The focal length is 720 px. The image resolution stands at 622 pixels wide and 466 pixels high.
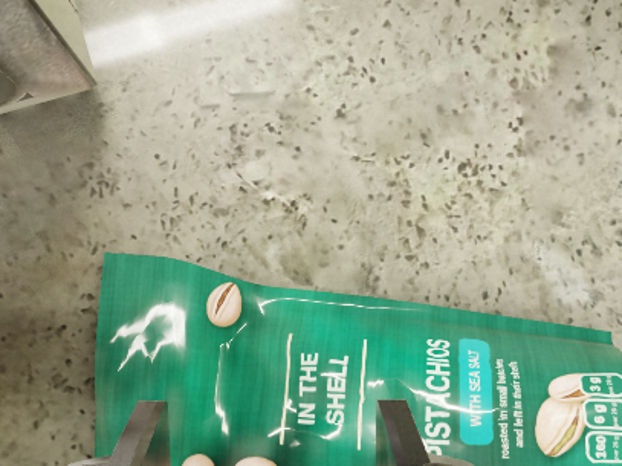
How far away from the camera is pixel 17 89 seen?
227 millimetres

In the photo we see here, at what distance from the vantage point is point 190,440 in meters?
0.273

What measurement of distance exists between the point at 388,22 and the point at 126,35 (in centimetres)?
11.0

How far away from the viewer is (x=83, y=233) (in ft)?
0.946

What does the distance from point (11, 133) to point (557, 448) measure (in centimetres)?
23.8

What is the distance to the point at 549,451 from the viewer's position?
24.6 centimetres

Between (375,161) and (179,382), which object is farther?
(375,161)

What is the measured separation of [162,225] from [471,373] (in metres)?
0.133

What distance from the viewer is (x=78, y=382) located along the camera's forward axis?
28.4 centimetres

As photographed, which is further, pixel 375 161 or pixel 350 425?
pixel 375 161

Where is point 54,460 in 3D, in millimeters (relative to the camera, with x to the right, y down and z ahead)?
(-102, 90, 281)

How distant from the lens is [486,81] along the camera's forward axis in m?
0.307

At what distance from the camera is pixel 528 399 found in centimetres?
25.4

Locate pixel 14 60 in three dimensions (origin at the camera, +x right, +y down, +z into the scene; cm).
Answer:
(-8.7, -5.1, 20.8)

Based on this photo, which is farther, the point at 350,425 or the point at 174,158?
the point at 174,158

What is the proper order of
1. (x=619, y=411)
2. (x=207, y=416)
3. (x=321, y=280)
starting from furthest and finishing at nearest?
(x=321, y=280)
(x=207, y=416)
(x=619, y=411)

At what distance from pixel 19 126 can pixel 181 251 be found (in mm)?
83

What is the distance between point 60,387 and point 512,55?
23.2cm

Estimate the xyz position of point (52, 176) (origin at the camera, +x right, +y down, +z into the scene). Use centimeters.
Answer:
(-10.5, -2.3, 28.9)

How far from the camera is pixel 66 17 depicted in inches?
9.34

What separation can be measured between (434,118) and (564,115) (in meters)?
0.056

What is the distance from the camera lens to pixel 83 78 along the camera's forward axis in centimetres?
25.4

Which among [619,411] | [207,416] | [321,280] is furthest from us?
[321,280]
